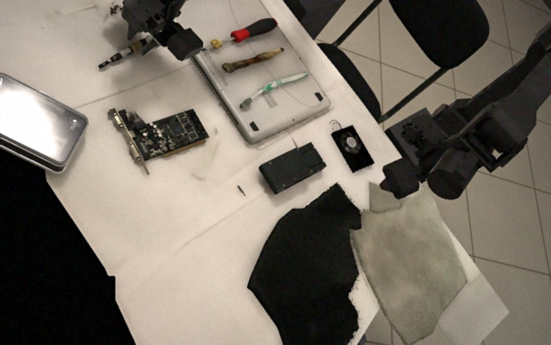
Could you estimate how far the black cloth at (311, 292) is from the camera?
1039 mm
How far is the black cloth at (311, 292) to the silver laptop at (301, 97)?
396 mm
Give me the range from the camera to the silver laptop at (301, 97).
1206 mm
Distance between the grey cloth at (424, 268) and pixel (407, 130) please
318 mm
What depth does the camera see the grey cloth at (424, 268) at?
1175 mm
